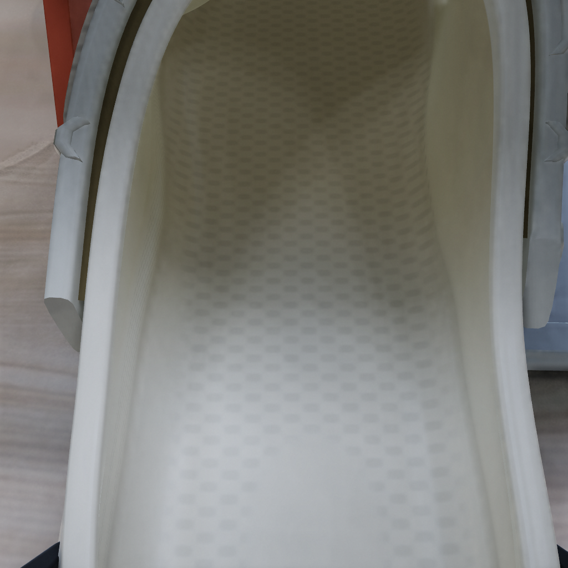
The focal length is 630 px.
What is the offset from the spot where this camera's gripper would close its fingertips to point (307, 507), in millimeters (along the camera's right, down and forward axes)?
(2, -6, 12)

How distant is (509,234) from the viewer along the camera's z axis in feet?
0.345

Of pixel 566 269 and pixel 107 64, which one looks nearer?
pixel 107 64

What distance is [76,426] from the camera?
101mm

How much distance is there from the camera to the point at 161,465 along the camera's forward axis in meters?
0.119

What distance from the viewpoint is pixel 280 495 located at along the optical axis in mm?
118

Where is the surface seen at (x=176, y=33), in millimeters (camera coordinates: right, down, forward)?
(-33, -76, 191)

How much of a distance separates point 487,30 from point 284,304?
0.223 feet

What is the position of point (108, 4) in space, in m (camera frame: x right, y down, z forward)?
(-0.029, -0.045, 0.102)

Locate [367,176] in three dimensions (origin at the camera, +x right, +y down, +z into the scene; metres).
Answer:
(0.022, -0.028, 0.165)

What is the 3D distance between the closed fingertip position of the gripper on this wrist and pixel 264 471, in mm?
20

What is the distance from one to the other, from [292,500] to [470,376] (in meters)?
0.040

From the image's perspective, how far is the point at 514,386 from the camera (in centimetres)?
10.0

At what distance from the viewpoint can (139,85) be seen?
106 mm

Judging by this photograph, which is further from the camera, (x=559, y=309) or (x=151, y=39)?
(x=559, y=309)

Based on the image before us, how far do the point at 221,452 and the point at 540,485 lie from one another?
5.8 centimetres

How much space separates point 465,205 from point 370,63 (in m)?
0.087

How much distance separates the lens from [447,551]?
0.111 m

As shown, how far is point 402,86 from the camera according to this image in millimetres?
184

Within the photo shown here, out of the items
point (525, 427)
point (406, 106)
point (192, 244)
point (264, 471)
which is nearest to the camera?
point (525, 427)

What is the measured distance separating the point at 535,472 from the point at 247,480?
52mm

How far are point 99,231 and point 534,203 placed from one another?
2.90 inches

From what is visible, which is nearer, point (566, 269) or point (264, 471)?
point (264, 471)

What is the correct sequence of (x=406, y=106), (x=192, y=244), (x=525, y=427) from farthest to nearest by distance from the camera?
(x=406, y=106) > (x=192, y=244) > (x=525, y=427)

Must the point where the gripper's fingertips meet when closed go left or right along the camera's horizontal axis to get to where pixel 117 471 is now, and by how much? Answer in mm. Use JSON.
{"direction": "left", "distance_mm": 32}

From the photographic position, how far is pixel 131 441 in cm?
11.6
